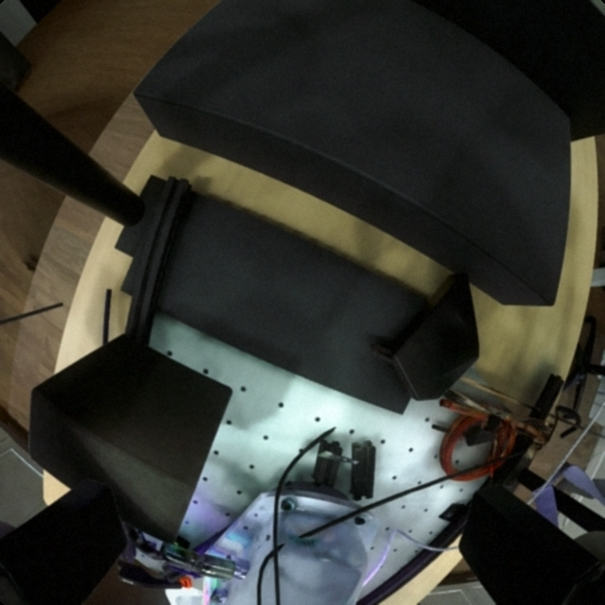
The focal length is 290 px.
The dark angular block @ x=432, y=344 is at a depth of 25.7 centimeters.
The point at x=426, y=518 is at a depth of 29.6 centimeters.
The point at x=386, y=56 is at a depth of 20.4 centimeters.
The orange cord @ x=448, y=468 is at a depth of 27.7 centimeters.
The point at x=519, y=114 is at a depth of 22.1 centimeters.
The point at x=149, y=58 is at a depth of 95.5 centimeters.
